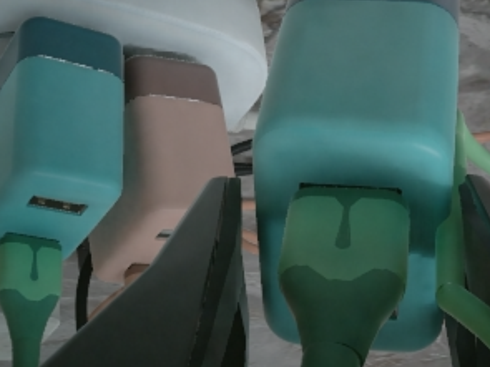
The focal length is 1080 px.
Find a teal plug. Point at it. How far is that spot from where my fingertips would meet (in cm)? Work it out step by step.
Where the fingertips would meet: pixel (356, 216), depth ≈ 15.5 cm
Teal plug: pixel (65, 133), depth ≈ 24.4 cm
Ahead = object depth − fingertip depth = 24.4 − 15.5 = 8.9 cm
Right of the fingertips ≈ -6.2 cm
Down from the fingertips ≈ -1.0 cm
Distance = √(ahead² + right² + down²) = √(8.9² + (-6.2)² + (-1.0)²) = 10.9 cm
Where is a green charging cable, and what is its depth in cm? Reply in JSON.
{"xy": [452, 228], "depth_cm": 13.7}
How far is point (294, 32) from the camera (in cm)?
15.2
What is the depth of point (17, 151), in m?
0.238
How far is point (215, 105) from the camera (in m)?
0.274
